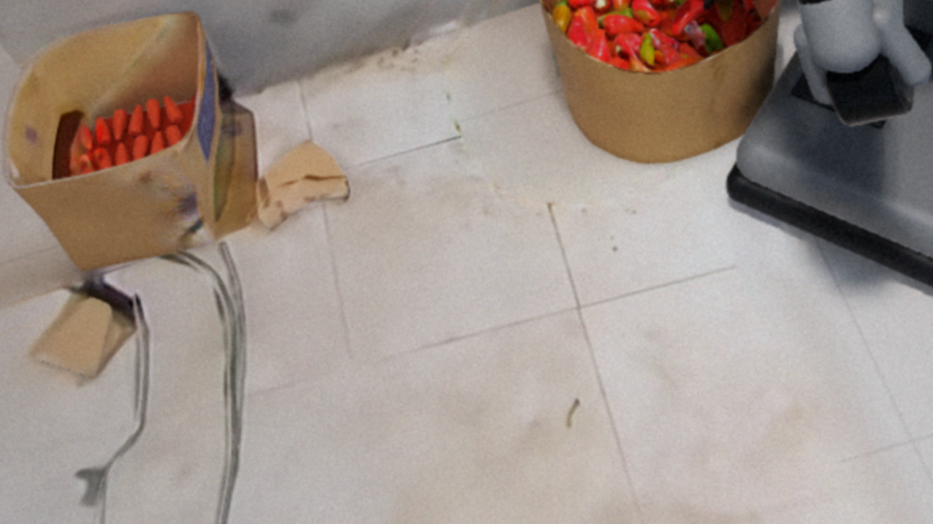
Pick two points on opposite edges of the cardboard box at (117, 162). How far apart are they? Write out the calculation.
Real size ≈ 42.9 cm
Endpoints: (90, 30), (138, 259)
Apparent size = √((138 − 90)² + (259 − 30)²) = 234 px
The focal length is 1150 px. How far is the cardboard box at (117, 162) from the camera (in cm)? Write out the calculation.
Depth = focal length × real size ÷ apparent size = 1150 × 42.9 ÷ 234 = 210.8 cm
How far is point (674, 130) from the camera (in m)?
1.944
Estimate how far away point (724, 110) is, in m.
1.937
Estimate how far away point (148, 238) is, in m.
2.093
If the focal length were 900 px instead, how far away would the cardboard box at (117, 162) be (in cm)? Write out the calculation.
Depth = focal length × real size ÷ apparent size = 900 × 42.9 ÷ 234 = 165.0 cm
